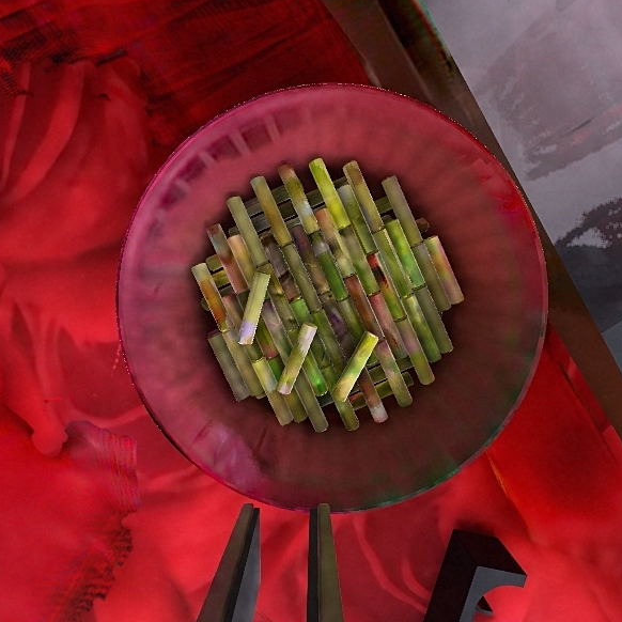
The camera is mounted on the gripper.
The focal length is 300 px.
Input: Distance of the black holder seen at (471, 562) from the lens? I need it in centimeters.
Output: Around 16.8 centimetres.
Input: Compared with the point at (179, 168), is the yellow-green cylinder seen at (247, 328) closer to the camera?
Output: Nope
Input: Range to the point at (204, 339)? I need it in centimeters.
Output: About 16.7 centimetres from the camera.
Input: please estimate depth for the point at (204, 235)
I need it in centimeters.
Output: Somewhere near 15.6 centimetres.
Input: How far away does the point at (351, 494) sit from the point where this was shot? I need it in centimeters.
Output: 13.8 centimetres.
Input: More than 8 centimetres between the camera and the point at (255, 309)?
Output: Yep
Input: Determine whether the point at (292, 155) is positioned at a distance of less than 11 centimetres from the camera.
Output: Nope
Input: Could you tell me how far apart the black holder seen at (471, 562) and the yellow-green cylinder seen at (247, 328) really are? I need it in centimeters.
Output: I get 16.9 centimetres.
